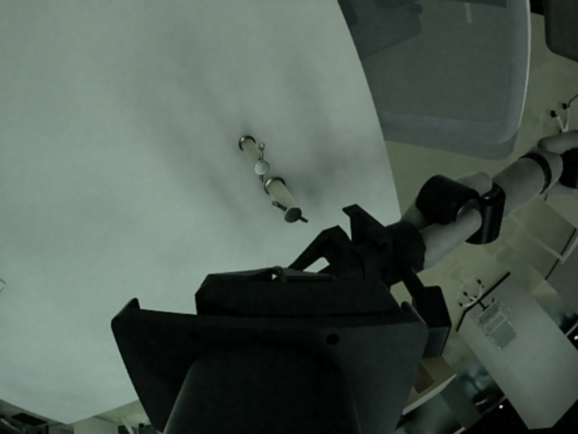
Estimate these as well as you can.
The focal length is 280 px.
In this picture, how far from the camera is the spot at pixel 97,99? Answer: Estimated at 0.210 m.
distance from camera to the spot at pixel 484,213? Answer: 0.253 m.
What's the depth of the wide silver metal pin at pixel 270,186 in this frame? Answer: 0.328 m from the camera.
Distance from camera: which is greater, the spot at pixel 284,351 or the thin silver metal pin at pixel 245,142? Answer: The thin silver metal pin at pixel 245,142 sits farther back.
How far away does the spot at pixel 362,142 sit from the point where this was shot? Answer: It's roughly 0.350 m from the lens.
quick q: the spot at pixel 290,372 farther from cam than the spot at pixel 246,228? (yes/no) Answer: no
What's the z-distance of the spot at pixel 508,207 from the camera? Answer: The depth is 0.271 m.
